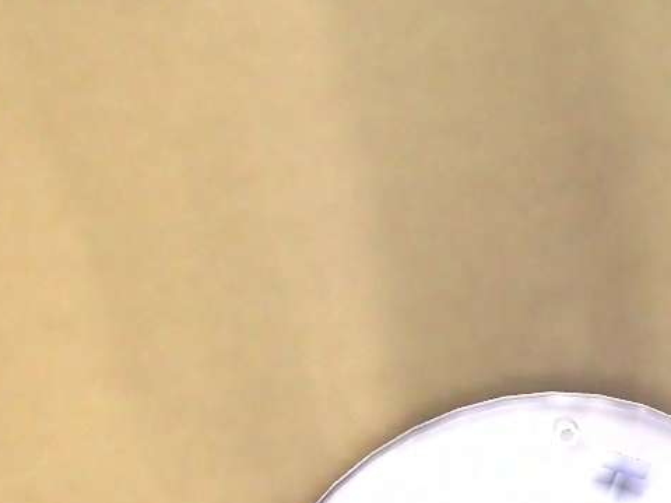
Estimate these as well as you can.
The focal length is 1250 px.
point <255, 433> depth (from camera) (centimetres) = 17.6
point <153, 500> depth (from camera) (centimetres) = 18.0
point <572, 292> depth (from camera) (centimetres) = 16.7
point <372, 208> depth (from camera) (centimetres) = 16.5
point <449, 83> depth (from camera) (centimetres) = 16.0
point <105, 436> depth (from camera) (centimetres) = 17.8
